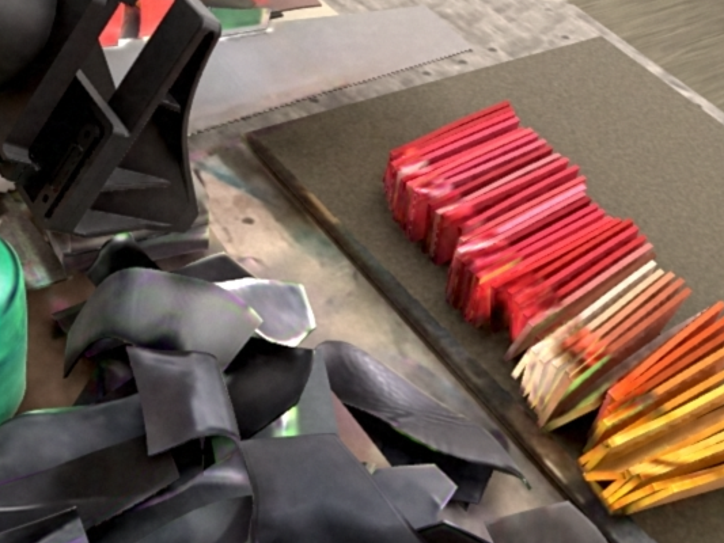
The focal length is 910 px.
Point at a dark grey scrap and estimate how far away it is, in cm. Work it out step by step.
Location: (171, 397)
Edges: (142, 411), (227, 393)
Apparent size = √((227 - 142)² + (411 - 393)²) = 87 px
Physical size ≈ 3.1 cm
Depth = focal length · physical size / apparent size = 910 · 3.1 / 87 = 32.4 cm
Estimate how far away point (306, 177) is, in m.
0.53
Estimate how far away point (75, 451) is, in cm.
33.0
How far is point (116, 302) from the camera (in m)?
0.37
